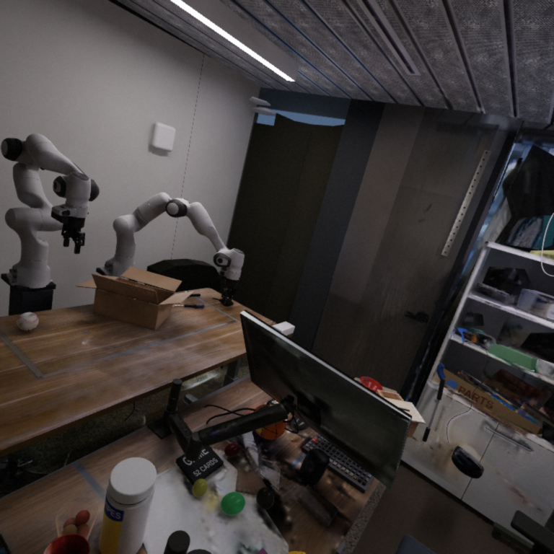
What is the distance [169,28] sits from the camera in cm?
245.7

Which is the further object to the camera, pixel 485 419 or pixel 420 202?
pixel 420 202

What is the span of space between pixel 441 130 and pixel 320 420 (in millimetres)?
2338

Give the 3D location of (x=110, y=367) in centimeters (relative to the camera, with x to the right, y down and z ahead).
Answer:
(-63.3, 34.3, 134.6)

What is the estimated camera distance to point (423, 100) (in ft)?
8.208

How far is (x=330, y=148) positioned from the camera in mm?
3109

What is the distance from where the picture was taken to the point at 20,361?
4.098ft

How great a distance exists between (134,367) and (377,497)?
1.766 m

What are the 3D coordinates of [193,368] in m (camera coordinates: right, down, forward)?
(-0.347, 0.383, 1.478)

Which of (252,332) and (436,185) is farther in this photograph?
(436,185)

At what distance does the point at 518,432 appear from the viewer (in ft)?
6.893

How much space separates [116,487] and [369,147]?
2.801 m

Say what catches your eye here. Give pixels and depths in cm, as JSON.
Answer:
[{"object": "brown cardboard box", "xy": [139, 309], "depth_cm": 167.8}, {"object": "white wipes canister", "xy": [125, 525], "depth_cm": 82.3}]

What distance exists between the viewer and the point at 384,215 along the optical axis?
2.854m

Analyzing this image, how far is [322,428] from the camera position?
1.190 m

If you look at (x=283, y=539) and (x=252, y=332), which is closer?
(x=283, y=539)

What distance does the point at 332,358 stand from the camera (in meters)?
3.216

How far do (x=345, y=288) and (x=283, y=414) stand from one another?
211.9 cm
